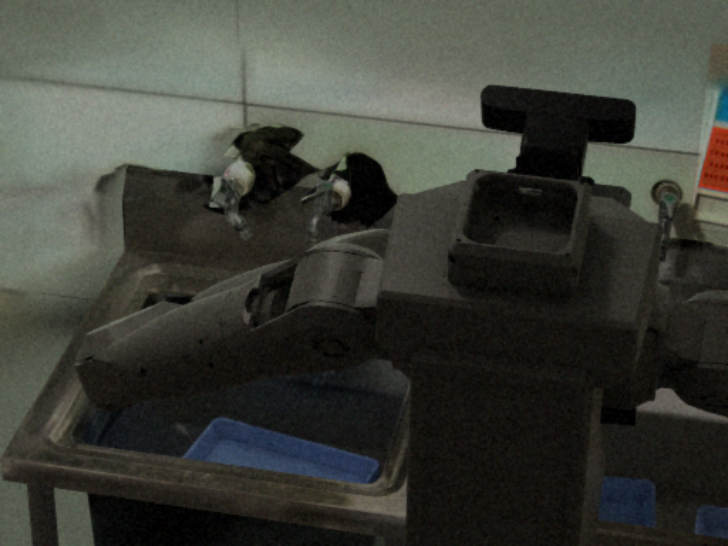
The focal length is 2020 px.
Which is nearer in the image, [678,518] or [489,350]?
[489,350]

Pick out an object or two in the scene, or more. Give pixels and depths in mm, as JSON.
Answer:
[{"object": "black cloth", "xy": [275, 164], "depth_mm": 3088}]

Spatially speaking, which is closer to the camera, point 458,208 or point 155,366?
point 458,208

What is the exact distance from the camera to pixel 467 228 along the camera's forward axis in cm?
205.1

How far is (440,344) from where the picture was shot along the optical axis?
6.614ft

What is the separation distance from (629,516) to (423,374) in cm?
116.5

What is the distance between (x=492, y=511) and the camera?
2.106m

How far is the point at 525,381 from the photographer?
2006mm

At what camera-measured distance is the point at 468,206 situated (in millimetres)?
2014

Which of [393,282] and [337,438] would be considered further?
[337,438]

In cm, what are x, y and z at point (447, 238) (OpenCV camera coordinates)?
(8.4, -3.5, 205.5)

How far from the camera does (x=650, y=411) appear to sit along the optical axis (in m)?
3.106

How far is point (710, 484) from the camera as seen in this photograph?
124.03 inches

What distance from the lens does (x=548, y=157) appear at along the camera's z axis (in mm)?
2226

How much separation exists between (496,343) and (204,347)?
0.491 m

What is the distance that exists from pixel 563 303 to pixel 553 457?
6.78 inches

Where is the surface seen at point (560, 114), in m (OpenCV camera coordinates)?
(0.220, -0.177, 2.262)

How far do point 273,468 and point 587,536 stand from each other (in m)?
0.986
